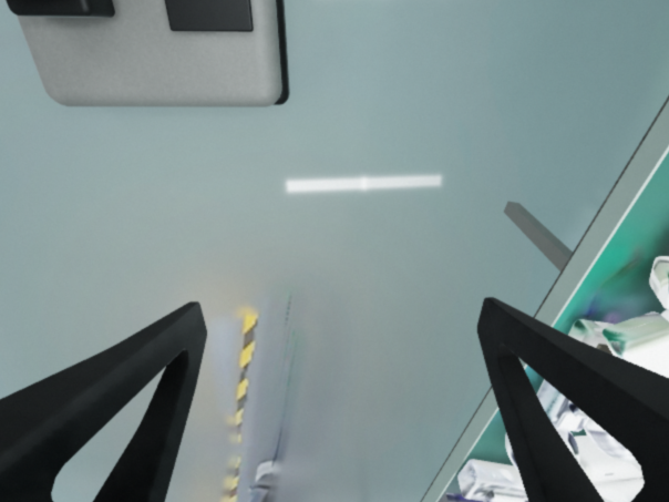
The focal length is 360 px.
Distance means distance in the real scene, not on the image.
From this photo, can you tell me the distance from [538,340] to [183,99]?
31.62 inches

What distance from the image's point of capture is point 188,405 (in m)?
0.106

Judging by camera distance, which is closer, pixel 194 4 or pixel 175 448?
pixel 175 448

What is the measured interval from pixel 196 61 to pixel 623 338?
2.511 ft

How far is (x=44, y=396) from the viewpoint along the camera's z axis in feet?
0.207

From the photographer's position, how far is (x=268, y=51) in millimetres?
690

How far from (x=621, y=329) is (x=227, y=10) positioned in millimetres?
734

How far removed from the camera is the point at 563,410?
0.319m

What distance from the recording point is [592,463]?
1.200 feet

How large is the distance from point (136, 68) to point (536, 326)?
82.8 centimetres

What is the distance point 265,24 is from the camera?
2.185ft

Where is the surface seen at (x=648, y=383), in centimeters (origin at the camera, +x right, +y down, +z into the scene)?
(5.5, 2.3, 6.3)

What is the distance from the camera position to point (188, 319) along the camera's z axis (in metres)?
0.105

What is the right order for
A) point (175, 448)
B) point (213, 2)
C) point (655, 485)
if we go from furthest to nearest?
1. point (213, 2)
2. point (175, 448)
3. point (655, 485)

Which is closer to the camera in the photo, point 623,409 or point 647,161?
point 623,409

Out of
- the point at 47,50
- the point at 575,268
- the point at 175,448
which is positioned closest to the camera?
the point at 175,448

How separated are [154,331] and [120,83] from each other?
0.802m

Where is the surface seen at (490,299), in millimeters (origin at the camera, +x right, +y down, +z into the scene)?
(47, 15, 110)

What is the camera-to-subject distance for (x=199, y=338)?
11.4 centimetres

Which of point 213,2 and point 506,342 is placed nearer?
point 506,342

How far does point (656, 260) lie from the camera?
274 mm

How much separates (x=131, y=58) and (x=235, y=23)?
212 mm

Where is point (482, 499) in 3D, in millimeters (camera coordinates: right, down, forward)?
(168, 282, 414)
